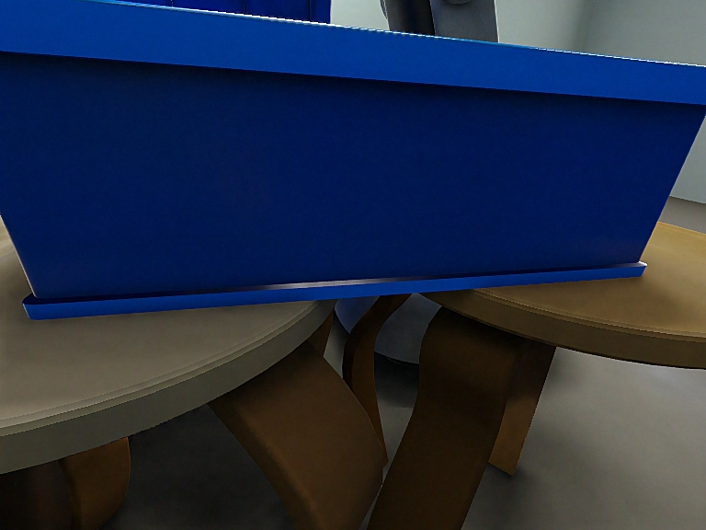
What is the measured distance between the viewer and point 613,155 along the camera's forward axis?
0.557 ft

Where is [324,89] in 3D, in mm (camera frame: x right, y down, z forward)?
(-10, -65, 129)

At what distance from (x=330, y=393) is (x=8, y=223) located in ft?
0.478

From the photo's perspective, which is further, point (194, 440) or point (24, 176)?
point (194, 440)

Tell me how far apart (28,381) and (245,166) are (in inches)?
3.88

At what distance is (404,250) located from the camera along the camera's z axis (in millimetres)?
166

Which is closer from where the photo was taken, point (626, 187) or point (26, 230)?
point (26, 230)

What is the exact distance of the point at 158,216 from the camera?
0.440 ft

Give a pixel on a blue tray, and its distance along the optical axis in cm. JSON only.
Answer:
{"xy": [218, 106], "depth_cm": 12.3}

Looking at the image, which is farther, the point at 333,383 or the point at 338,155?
the point at 333,383

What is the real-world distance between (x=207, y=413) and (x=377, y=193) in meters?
0.619

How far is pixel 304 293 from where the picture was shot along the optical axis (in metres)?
0.159

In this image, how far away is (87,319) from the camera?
139 mm

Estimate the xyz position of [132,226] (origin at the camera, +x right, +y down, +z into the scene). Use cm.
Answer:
(-8.5, -1.5, 13.3)

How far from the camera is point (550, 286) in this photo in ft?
0.616

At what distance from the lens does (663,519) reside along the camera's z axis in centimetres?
48.5

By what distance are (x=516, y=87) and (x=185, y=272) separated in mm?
157

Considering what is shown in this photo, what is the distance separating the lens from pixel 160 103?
0.119 metres
